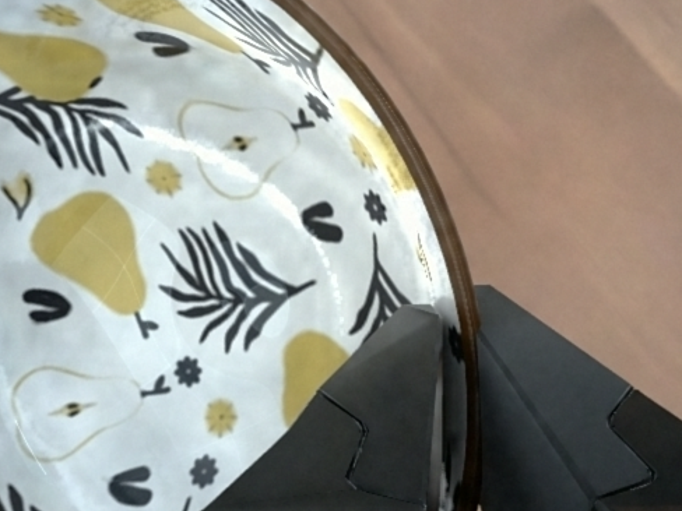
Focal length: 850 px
Camera distance of pixel <236, 468>? [inches] Roughly is fine. Spell it out. Answer: six inches
which one closer to camera, pixel <146, 179> or pixel <660, 203>? Answer: pixel <146, 179>
Distance of pixel <517, 191> from the lens? [inches] Roughly is fine. Spell it out. Answer: twelve inches
From the camera, how far is pixel <681, 320>? [inches] Roughly is fine. Spell it out. Answer: eleven inches
i need the depth for pixel <603, 323>
[inches] Roughly is fine. Spell it out. Answer: eleven inches
Find the real distance, not the image one, between pixel <146, 179> and pixel <660, 203>. [inches] Roughly is fine. Spell it out. Answer: seven inches
